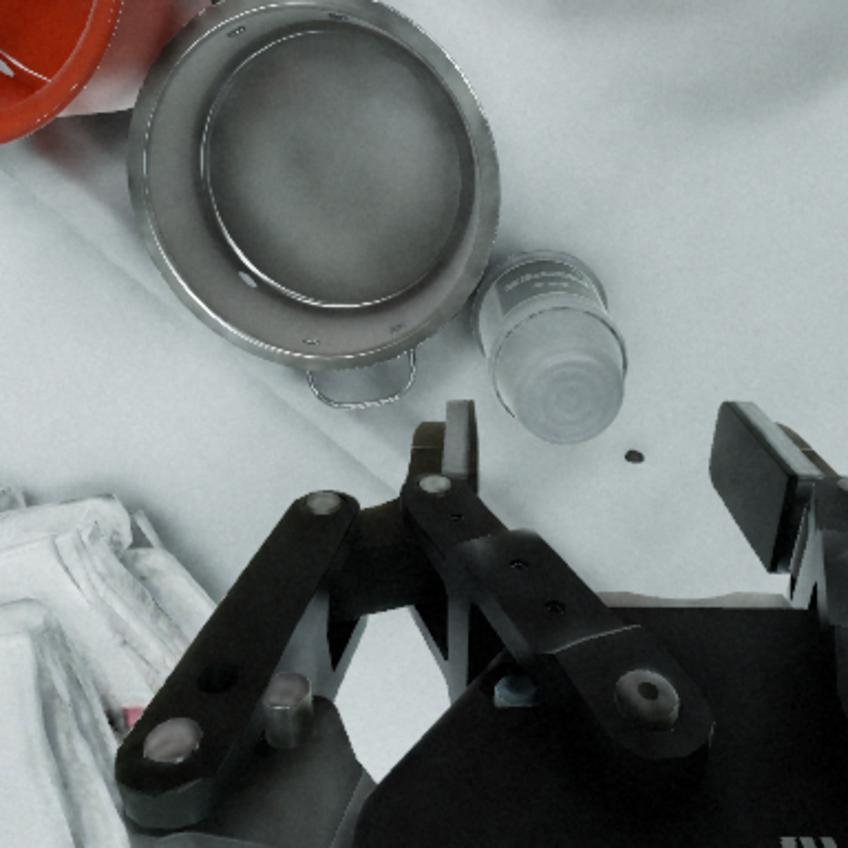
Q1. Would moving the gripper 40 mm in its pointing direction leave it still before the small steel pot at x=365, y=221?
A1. yes

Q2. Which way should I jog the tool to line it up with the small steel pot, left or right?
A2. The small steel pot is positioned to the gripper's left.

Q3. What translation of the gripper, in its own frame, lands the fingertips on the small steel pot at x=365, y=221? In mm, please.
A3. Measured from the fingertips in the gripper's own frame, the small steel pot at x=365, y=221 lies 61 mm to the left, 35 mm up and 81 mm forward.

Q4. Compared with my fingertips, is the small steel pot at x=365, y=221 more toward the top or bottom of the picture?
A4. The small steel pot at x=365, y=221 is closer to the top edge than the fingertips.

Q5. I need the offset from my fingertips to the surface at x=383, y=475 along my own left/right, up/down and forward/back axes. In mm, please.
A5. To bring the fingertips to the surface at x=383, y=475, the gripper must move 57 mm to the left, 45 mm down and 58 mm forward.

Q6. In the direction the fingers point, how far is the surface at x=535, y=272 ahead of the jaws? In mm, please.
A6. In the gripper's forward direction, the gap from the tips to the surface at x=535, y=272 measures 64 mm.

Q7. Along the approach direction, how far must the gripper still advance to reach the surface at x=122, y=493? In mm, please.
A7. Only counting the approach direction, the surface at x=122, y=493 is forward of the fingertip plane by 88 mm.

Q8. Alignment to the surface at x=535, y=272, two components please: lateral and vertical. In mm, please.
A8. The horizontal and vertical correction to target the surface at x=535, y=272 is 8 mm to the left and 23 mm up.

